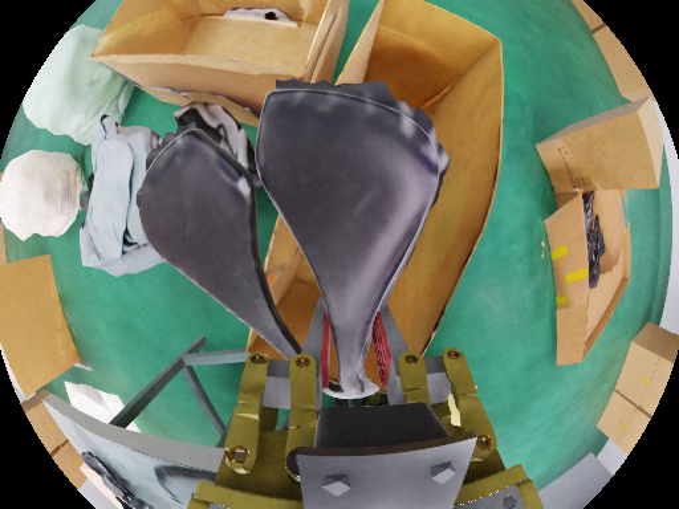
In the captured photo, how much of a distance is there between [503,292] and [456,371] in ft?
3.720

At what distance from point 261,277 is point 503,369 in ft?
4.734

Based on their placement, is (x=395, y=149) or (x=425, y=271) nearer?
(x=395, y=149)

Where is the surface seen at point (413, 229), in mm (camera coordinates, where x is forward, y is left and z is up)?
(109, -34, 11)

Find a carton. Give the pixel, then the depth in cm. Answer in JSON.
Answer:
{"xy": [561, 154], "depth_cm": 70.3}

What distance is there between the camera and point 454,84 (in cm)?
56.4

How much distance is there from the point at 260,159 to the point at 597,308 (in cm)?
182.4

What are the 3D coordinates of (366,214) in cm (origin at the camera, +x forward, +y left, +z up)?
(10.1, -1.1, 1.7)

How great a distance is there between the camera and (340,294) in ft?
0.387

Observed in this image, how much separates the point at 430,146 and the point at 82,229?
36.33 inches

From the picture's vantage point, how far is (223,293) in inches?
4.56

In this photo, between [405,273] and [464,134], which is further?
[405,273]

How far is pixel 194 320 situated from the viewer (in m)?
0.968

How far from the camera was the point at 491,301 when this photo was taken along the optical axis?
956 millimetres

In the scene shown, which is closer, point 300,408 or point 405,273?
point 300,408

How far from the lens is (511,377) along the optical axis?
1.029 m

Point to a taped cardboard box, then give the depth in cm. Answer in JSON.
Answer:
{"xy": [574, 325], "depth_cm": 84.8}

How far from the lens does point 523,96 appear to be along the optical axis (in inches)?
31.63

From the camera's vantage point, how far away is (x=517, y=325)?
0.979 meters
